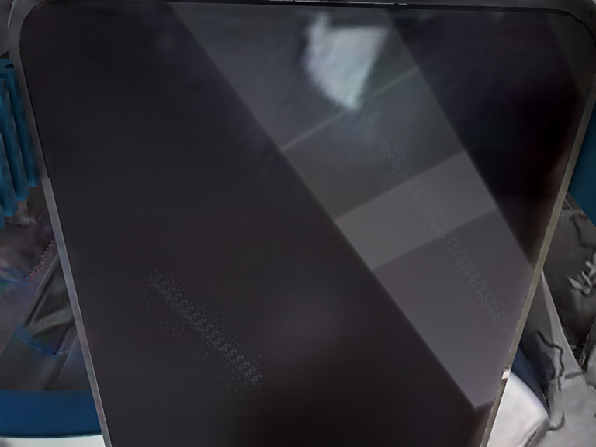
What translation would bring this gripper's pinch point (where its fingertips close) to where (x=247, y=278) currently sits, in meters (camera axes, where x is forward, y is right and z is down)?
(0.007, -0.009, 0.023)

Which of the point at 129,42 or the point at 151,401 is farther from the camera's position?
the point at 151,401

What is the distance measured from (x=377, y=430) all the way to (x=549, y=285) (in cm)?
38.2

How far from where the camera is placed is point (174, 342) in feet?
0.340

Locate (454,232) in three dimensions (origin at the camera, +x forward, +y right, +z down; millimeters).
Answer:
(91, 23, 1)

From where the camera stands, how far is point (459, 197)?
87mm

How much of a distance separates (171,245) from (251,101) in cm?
2.6

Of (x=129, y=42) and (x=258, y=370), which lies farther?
(x=258, y=370)

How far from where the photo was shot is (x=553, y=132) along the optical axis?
8.1cm

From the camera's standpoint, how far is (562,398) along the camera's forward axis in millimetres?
384

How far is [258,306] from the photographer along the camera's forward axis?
0.325 feet

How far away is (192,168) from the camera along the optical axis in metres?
0.085

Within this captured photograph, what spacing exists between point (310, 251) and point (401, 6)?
0.037 meters

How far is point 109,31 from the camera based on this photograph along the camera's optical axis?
0.244 feet

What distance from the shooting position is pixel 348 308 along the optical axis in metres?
0.099

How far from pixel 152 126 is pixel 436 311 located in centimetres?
5.2

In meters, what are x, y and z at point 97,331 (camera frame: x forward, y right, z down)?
(0.102, -0.033, 0.018)

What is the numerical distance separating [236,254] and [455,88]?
1.55 inches

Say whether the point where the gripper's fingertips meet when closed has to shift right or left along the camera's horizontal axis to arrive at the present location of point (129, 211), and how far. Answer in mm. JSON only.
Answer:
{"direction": "left", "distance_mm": 25}

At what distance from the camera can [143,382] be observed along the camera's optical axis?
10.9 cm

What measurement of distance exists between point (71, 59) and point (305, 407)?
71 mm

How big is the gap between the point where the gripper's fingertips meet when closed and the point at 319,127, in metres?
0.007

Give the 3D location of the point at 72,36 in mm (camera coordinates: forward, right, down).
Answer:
(75, -27, -23)
